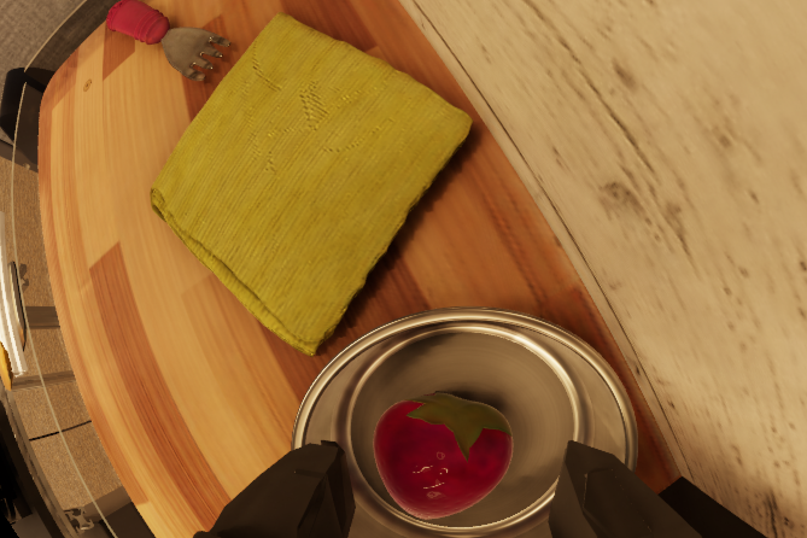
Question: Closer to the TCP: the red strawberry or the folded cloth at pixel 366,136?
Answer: The red strawberry.

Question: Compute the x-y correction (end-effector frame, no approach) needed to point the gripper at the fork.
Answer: Left 128 mm, up 143 mm.

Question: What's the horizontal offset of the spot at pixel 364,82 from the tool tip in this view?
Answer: Left 31 mm.

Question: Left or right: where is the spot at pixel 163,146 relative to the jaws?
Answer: Left.

